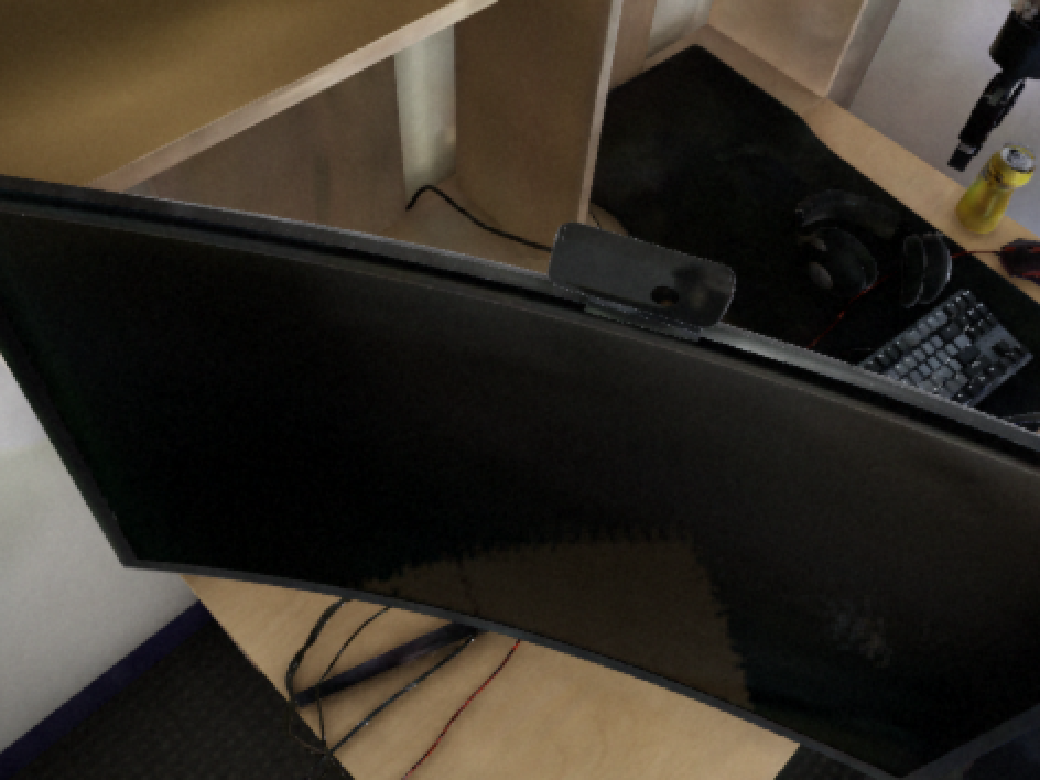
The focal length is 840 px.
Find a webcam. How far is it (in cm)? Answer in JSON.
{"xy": [670, 298], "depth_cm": 40.8}
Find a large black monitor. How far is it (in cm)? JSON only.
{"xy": [1014, 576], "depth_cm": 49.5}
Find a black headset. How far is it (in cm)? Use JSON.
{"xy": [833, 274], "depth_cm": 111.1}
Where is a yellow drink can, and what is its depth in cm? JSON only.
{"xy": [992, 181], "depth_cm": 121.1}
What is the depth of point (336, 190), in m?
1.02
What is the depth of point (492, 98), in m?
1.01
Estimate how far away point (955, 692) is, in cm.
60.6
